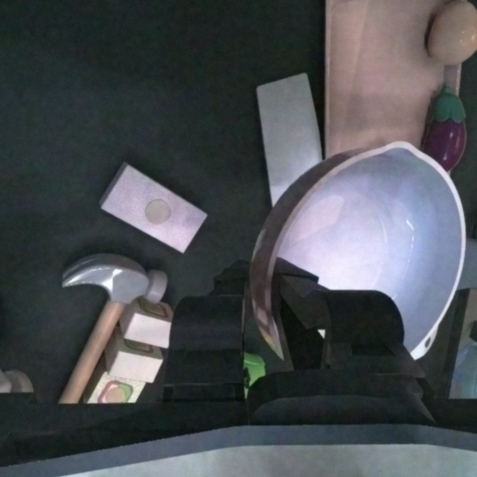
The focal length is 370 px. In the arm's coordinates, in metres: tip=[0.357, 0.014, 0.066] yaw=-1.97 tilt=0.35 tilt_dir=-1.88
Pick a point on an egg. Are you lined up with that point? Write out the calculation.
Egg: pixel (450, 25)
Spot straight below the gripper: (189, 215)
Gap right in the picture ≈ 0.227 m
Gap up in the picture ≈ 0.144 m
Picture right, in the arm's axes = (cos(yaw), sin(yaw)) = (cos(-1.97), sin(-1.97)) = (-0.389, -0.921)
Picture up, in the arm's axes = (-sin(yaw), cos(yaw)) = (0.921, -0.389)
Move = gap right × picture right + gap up × picture up = 0.227 × (-0.389, -0.921) + 0.144 × (0.921, -0.389) = (0.044, -0.265) m
Target = tip + move = (0.357, 0.014) + (0.044, -0.265) = (0.401, -0.251) m
Length of the move = √(0.044² + (-0.265)²) = 0.269 m
Lined up (within 0.02 m)? 0.269 ≥ 0.02, so no
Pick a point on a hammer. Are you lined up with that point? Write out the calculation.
Hammer: pixel (121, 279)
Spot straight below the gripper: (189, 215)
Gap right in the picture ≈ -0.054 m
Gap up in the picture ≈ -0.042 m
Picture right, in the arm's axes = (cos(yaw), sin(yaw)) = (cos(-1.97), sin(-1.97)) = (-0.389, -0.921)
Picture up, in the arm's axes = (-sin(yaw), cos(yaw)) = (0.921, -0.389)
Move = gap right × picture right + gap up × picture up = -0.054 × (-0.389, -0.921) + (-0.042) × (0.921, -0.389) = (-0.018, 0.066) m
Target = tip + move = (0.357, 0.014) + (-0.018, 0.066) = (0.339, 0.080) m
Length of the move = √((-0.018)² + 0.066²) = 0.068 m
Lined up (within 0.02 m)? 0.068 ≥ 0.02, so no
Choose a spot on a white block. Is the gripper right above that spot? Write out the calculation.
White block: pixel (128, 193)
Spot straight below the gripper: (189, 215)
Gap right in the picture ≈ -0.044 m
Gap up in the picture ≈ 0.019 m
Picture right, in the arm's axes = (cos(yaw), sin(yaw)) = (cos(-1.97), sin(-1.97)) = (-0.389, -0.921)
Picture up, in the arm's axes = (-sin(yaw), cos(yaw)) = (0.921, -0.389)
Move = gap right × picture right + gap up × picture up = -0.044 × (-0.389, -0.921) + 0.019 × (0.921, -0.389) = (0.035, 0.033) m
Target = tip + move = (0.357, 0.014) + (0.035, 0.033) = (0.392, 0.047) m
Length of the move = √(0.035² + 0.033²) = 0.048 m
Lined up (within 0.02 m)? 0.048 ≥ 0.02, so no
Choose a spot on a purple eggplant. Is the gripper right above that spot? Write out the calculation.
Purple eggplant: pixel (446, 152)
Spot straight below the gripper: (189, 215)
Gap right in the picture ≈ 0.245 m
Gap up in the picture ≈ 0.040 m
Picture right, in the arm's axes = (cos(yaw), sin(yaw)) = (cos(-1.97), sin(-1.97)) = (-0.389, -0.921)
Picture up, in the arm's axes = (-sin(yaw), cos(yaw)) = (0.921, -0.389)
Move = gap right × picture right + gap up × picture up = 0.245 × (-0.389, -0.921) + 0.040 × (0.921, -0.389) = (-0.058, -0.241) m
Target = tip + move = (0.357, 0.014) + (-0.058, -0.241) = (0.299, -0.227) m
Length of the move = √((-0.058)² + (-0.241)²) = 0.248 m
Lined up (within 0.02 m)? 0.248 ≥ 0.02, so no
